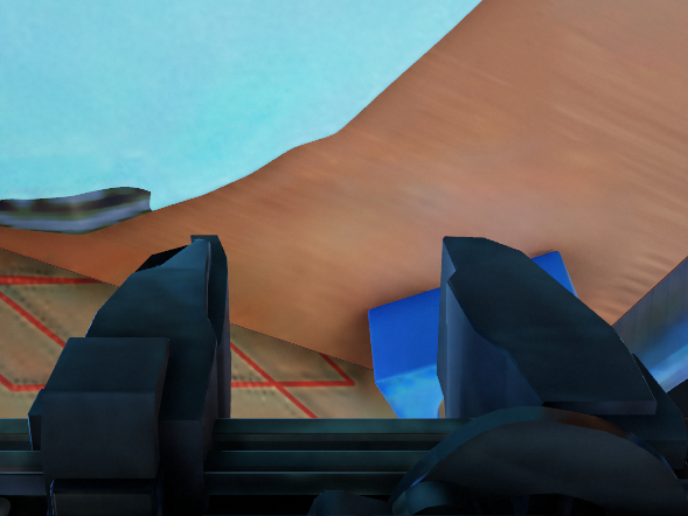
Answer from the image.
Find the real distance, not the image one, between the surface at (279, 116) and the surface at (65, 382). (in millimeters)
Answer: They're about 135 millimetres apart.
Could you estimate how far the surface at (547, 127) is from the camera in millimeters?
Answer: Maybe 228 millimetres.
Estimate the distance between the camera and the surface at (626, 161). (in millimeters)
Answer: The depth is 237 millimetres.
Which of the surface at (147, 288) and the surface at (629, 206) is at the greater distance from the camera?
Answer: The surface at (629, 206) sits farther back.
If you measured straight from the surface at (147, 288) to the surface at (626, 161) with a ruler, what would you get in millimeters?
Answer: 161 millimetres
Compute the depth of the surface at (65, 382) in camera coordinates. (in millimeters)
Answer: Looks like 91 millimetres.
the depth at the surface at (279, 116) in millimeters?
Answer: The depth is 216 millimetres.
